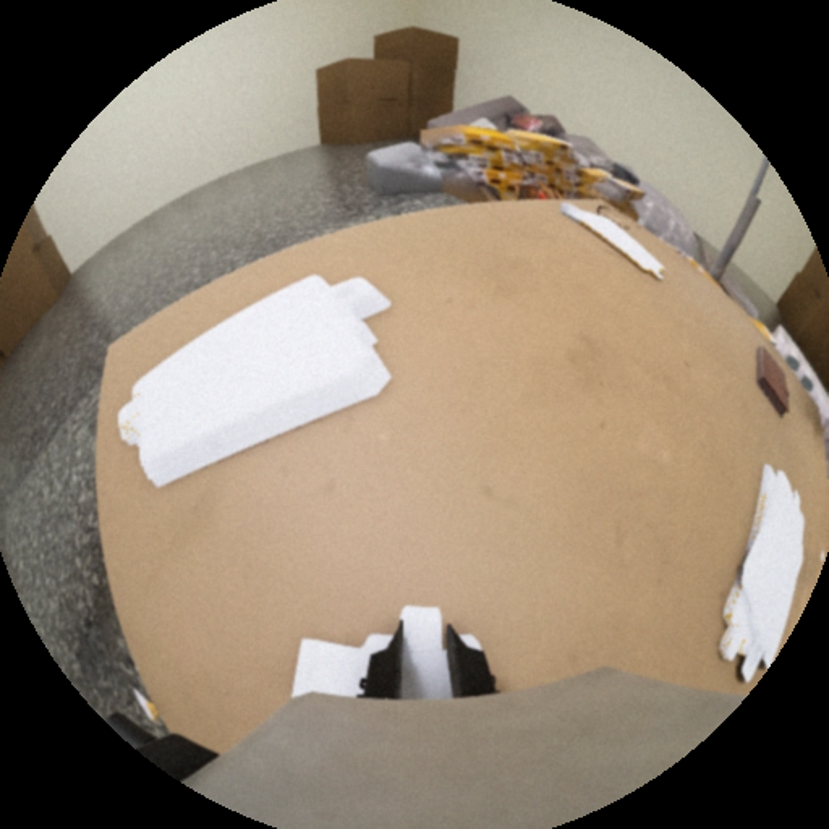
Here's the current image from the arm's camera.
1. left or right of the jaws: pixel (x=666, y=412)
Right.
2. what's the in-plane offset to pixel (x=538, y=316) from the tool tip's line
Right 11.3cm / up 21.2cm.
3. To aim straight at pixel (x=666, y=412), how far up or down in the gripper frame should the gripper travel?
Up 11.7cm.
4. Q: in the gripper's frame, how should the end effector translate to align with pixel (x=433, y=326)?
Right 1.1cm / up 19.1cm.
